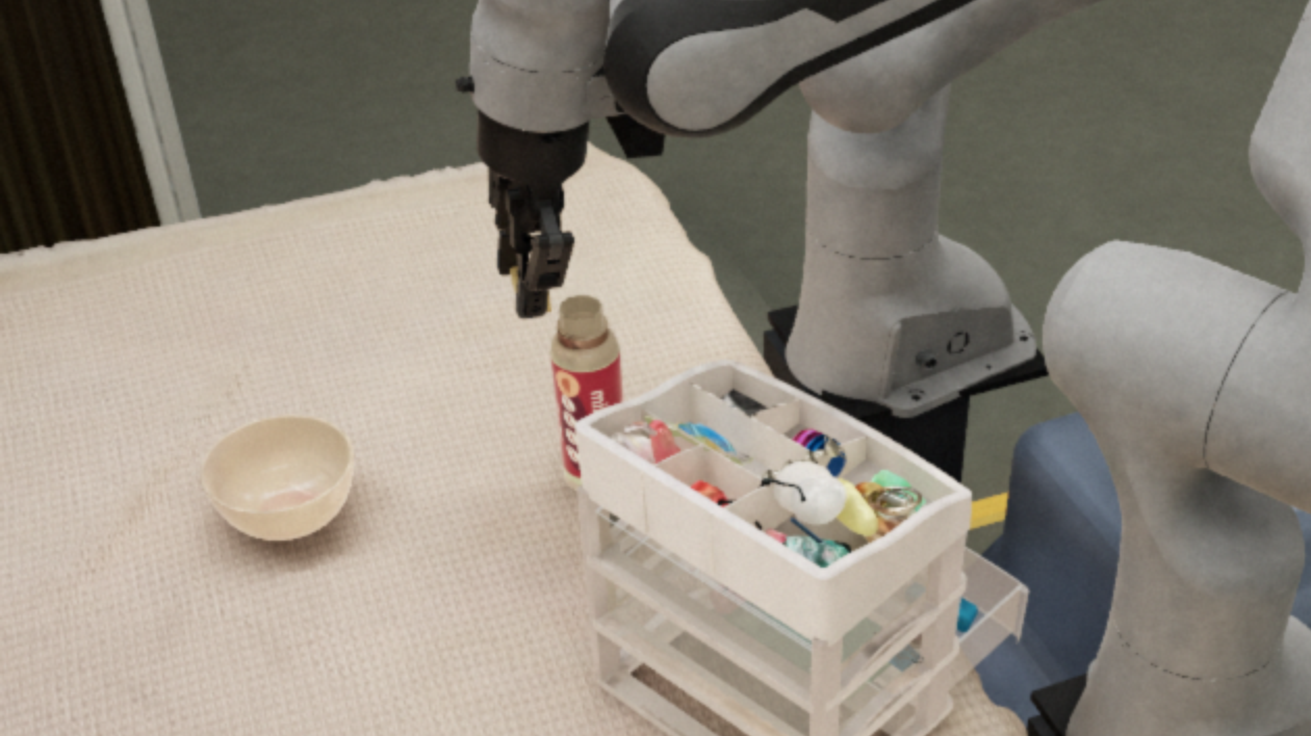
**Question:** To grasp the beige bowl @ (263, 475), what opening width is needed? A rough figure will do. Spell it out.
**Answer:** Twelve centimetres

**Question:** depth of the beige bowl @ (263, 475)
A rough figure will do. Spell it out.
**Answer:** One hundred forty-one centimetres

